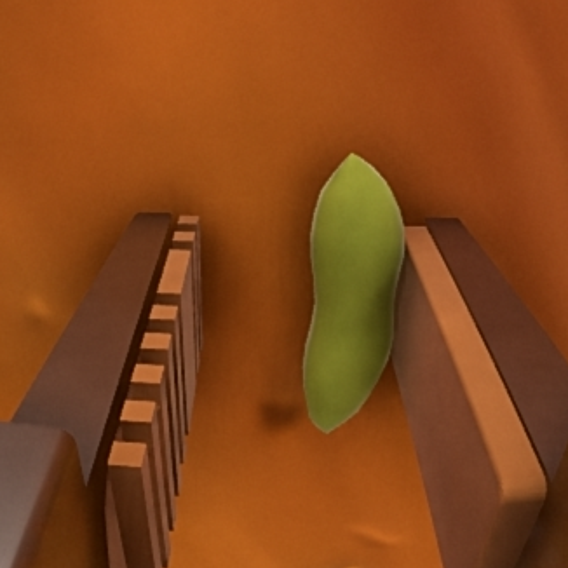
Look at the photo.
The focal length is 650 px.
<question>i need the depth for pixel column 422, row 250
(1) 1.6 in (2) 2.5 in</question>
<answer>(2)</answer>
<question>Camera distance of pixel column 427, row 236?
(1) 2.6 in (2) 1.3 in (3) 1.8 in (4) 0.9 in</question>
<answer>(1)</answer>
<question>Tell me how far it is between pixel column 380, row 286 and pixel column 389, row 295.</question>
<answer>0.1 in</answer>
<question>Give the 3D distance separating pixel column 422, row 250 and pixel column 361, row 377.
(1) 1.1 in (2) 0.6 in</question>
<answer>(2)</answer>
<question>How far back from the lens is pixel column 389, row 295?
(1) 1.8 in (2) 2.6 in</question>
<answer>(2)</answer>
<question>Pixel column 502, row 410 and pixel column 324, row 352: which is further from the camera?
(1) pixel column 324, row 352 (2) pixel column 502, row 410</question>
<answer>(1)</answer>
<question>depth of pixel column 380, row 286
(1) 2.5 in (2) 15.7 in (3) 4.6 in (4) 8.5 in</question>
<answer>(1)</answer>
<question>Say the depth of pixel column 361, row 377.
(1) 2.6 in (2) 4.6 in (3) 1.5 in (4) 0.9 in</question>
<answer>(1)</answer>
